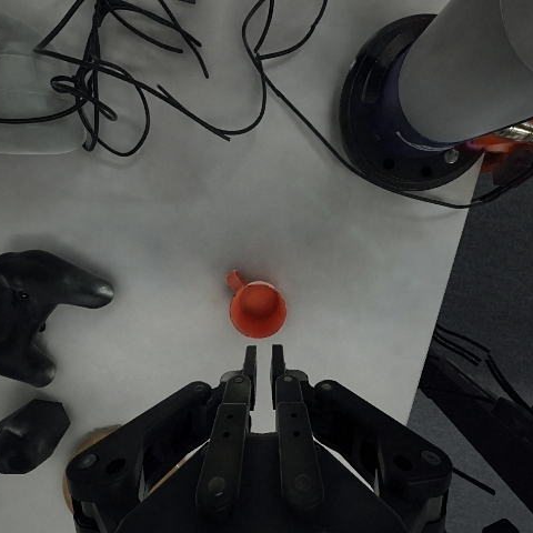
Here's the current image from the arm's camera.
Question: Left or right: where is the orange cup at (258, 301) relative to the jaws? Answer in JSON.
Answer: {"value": "left"}

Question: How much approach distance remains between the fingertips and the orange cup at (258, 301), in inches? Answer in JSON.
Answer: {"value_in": 5.3}

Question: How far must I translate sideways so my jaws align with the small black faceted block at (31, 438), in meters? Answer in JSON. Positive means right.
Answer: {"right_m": -0.252}

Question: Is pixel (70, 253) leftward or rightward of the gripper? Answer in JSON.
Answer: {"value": "left"}

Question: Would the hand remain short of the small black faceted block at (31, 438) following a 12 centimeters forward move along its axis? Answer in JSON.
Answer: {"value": false}

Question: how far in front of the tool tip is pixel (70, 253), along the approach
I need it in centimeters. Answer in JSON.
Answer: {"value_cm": 13.8}

